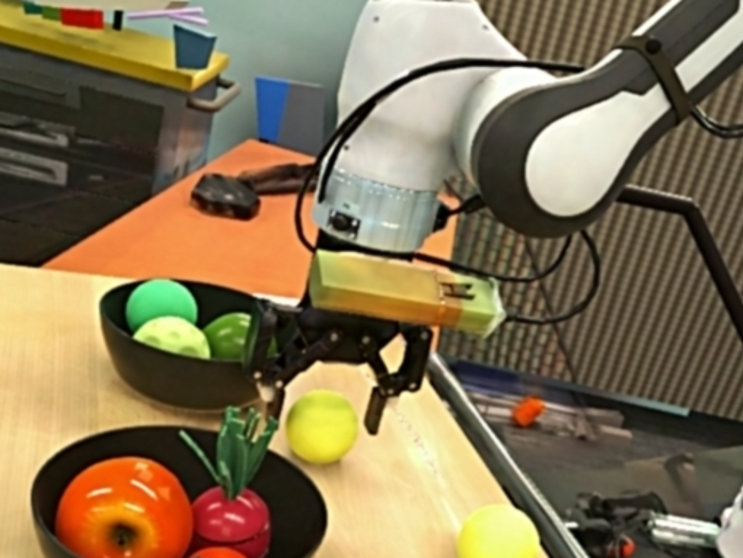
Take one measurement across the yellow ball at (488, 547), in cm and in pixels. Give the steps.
True size ~ 5.8 cm
Opposite edges: (457, 547), (539, 547)
Size in pixels = 539 - 457 = 82 px
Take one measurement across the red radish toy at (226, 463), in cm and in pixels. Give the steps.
True size ~ 8.3 cm
Opposite edges: (221, 541), (230, 406)
Size in pixels = sqrt((230 - 221)**2 + (541 - 406)**2) = 135 px
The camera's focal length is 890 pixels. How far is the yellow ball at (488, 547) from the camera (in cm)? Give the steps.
Depth = focal length * true size / size in pixels = 890 * 5.8 / 82 = 63.0 cm
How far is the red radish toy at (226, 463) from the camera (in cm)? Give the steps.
Depth = focal length * true size / size in pixels = 890 * 8.3 / 135 = 54.7 cm
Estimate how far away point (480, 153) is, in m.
0.567
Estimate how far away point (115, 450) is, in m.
0.584
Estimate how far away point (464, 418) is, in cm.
95.9
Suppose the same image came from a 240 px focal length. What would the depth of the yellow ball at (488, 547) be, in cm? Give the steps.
Depth = focal length * true size / size in pixels = 240 * 5.8 / 82 = 17.0 cm
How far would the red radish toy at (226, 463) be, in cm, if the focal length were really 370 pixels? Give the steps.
Depth = focal length * true size / size in pixels = 370 * 8.3 / 135 = 22.7 cm
